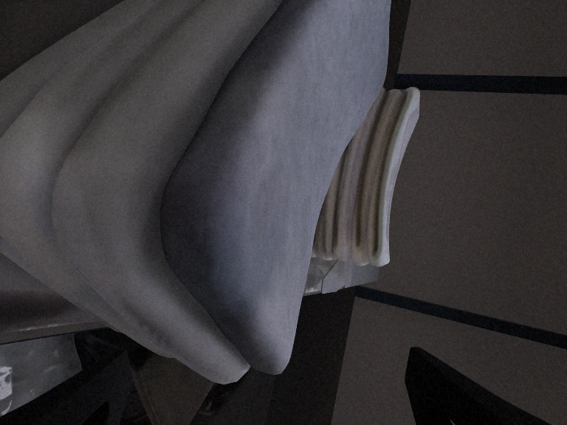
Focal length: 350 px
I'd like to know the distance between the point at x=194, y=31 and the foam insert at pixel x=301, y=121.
9.7 cm.
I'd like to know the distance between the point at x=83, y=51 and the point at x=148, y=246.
17.7 cm.
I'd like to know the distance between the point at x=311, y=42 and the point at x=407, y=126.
69.4 cm.
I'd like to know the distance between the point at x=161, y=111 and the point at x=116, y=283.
8.7 cm.
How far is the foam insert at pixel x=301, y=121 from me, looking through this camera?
26.8 cm.
